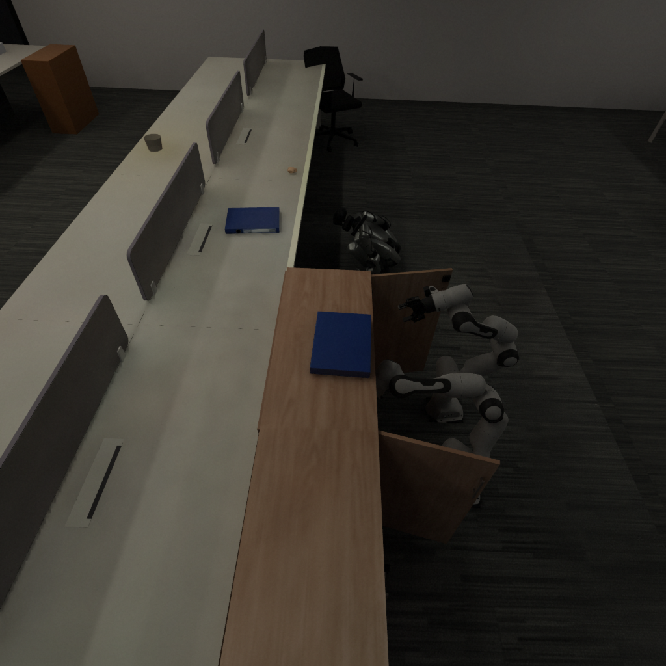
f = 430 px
Prompt: Do you know how wide the blue folder at pixel column 339, row 332 is?
Response: 0.8 feet

Prompt: The blue folder at pixel column 339, row 332 — depth?
Response: 5.8 feet

Prompt: I want to know how far the blue folder at pixel column 339, row 332 is from the cabinet door at pixel column 438, row 505.
Response: 2.7 feet

